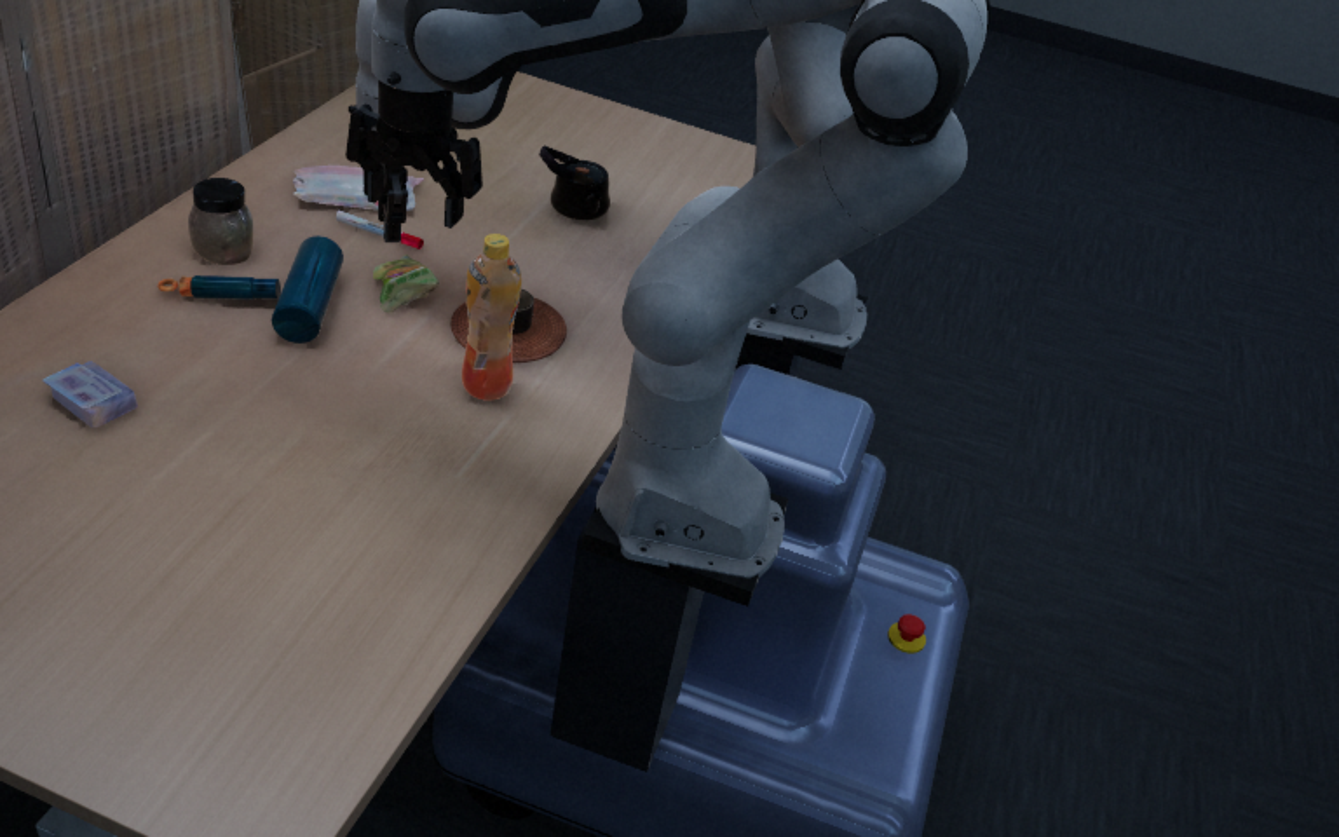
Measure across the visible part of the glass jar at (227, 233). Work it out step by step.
Real size: about 8.2 cm
Edge pixels: (190, 233), (252, 233)
Apparent size = 252 - 190 = 62 px
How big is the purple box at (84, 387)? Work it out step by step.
Real size: about 9.4 cm
Edge pixels: (61, 369), (120, 415)
Apparent size = sqrt((120 - 61)^2 + (415 - 369)^2) = 75 px
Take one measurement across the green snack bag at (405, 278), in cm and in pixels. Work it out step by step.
Real size: about 7.1 cm
Edge pixels: (382, 290), (428, 268)
Apparent size = sqrt((428 - 382)^2 + (290 - 268)^2) = 51 px
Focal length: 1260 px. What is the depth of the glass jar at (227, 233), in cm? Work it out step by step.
Distance = focal length * real size / apparent size = 1260 * 8.2 / 62 = 166.6 cm
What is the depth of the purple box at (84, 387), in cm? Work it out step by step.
Distance = focal length * real size / apparent size = 1260 * 9.4 / 75 = 157.9 cm
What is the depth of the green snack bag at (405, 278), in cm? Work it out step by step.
Distance = focal length * real size / apparent size = 1260 * 7.1 / 51 = 175.4 cm
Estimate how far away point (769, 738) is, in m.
1.784
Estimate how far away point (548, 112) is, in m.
2.282
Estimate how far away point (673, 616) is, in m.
1.487
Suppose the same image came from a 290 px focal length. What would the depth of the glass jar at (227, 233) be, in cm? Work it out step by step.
Distance = focal length * real size / apparent size = 290 * 8.2 / 62 = 38.4 cm
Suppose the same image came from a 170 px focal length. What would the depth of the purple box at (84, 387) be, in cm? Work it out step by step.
Distance = focal length * real size / apparent size = 170 * 9.4 / 75 = 21.3 cm
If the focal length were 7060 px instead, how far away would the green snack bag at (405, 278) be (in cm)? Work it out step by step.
Distance = focal length * real size / apparent size = 7060 * 7.1 / 51 = 982.9 cm
